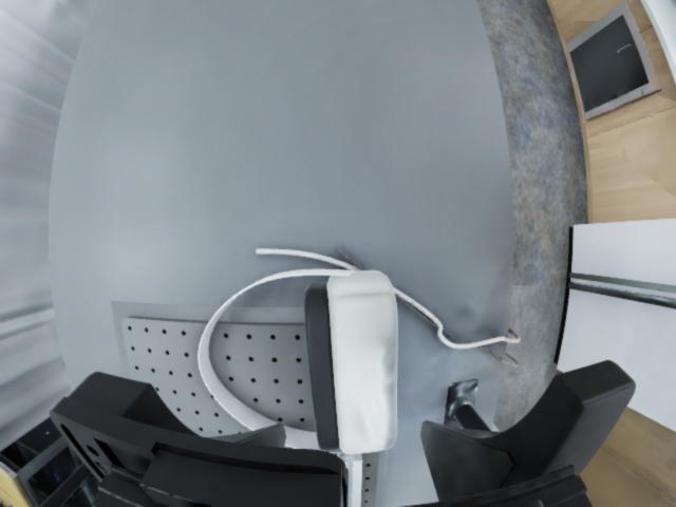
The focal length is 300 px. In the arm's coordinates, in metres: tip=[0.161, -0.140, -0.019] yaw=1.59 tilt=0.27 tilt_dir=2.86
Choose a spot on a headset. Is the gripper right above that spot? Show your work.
Headset: pixel (360, 326)
Where the gripper would land: (344, 371)
Offset right in the picture ≈ 0.014 m
Offset up in the picture ≈ 0.037 m
Picture right, in the arm's axes = (cos(yaw), sin(yaw)) = (cos(1.59), sin(1.59)) = (-0.019, 1.000)
Picture up, in the arm's axes = (-sin(yaw), cos(yaw)) = (-1.000, -0.019)
Move = offset right × picture right + offset up × picture up = 0.014 × (-0.019, 1.000) + 0.037 × (-1.000, -0.019) = (-0.037, 0.013) m
New position = tip + move = (0.161, -0.140) + (-0.037, 0.013) = (0.124, -0.127) m
Length of the move = √((-0.037)² + 0.013²) = 0.039 m
Lined up (within 0.02 m)? 0.039 ≥ 0.02, so no
